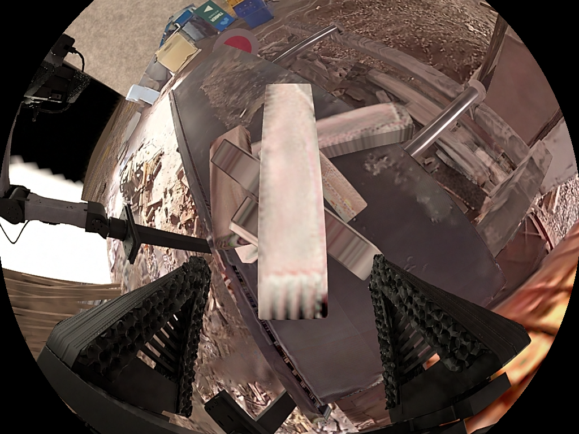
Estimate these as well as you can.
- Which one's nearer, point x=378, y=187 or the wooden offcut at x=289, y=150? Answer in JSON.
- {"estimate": "wooden offcut at x=289, y=150"}
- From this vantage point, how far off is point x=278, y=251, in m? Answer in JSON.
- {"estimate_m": 0.142}
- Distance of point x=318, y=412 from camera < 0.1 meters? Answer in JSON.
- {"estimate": false}
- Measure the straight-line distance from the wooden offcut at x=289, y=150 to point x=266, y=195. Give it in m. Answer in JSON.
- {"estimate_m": 0.046}
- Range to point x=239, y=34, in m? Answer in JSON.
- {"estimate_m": 0.591}
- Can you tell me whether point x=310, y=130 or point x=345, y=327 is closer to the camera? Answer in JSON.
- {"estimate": "point x=310, y=130"}
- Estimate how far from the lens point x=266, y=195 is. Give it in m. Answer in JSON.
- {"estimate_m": 0.154}
